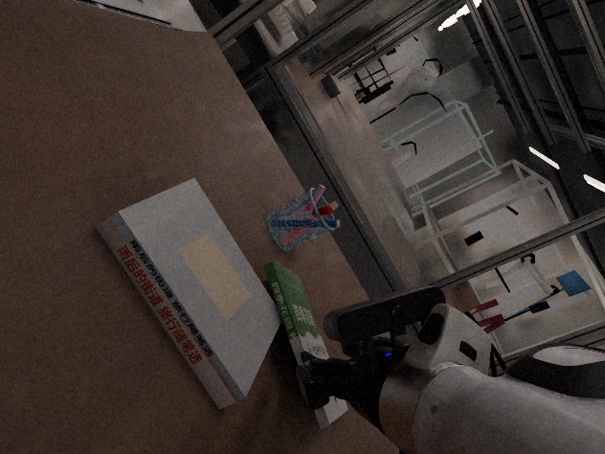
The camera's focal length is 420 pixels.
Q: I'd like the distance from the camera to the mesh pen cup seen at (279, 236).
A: 78.1cm
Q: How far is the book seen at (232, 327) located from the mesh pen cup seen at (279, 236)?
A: 31.6cm
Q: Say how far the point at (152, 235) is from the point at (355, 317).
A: 22.7cm
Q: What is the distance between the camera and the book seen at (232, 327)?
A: 48.4cm
